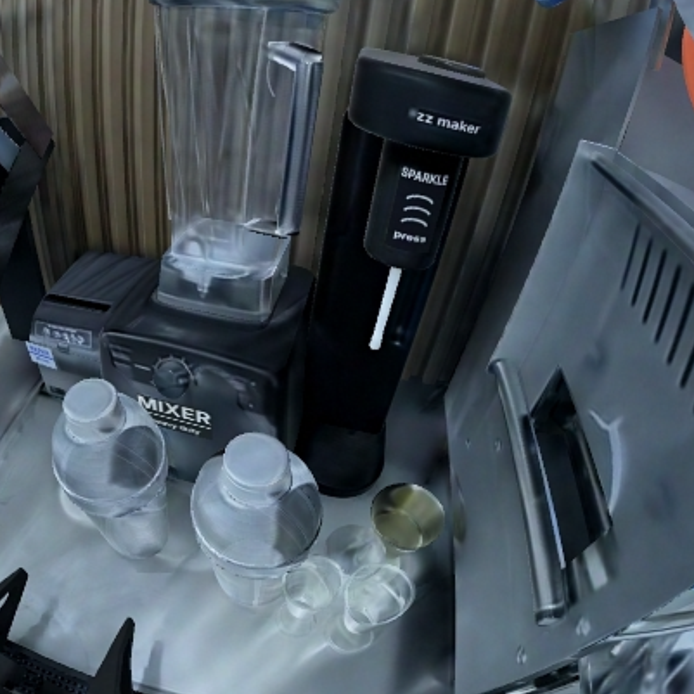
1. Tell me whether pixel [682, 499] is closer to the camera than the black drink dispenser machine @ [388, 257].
yes
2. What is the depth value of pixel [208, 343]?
~0.374 m
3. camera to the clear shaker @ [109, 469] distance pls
~0.272 m
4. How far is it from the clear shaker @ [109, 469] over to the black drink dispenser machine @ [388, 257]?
~0.238 m
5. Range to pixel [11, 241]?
~0.396 m
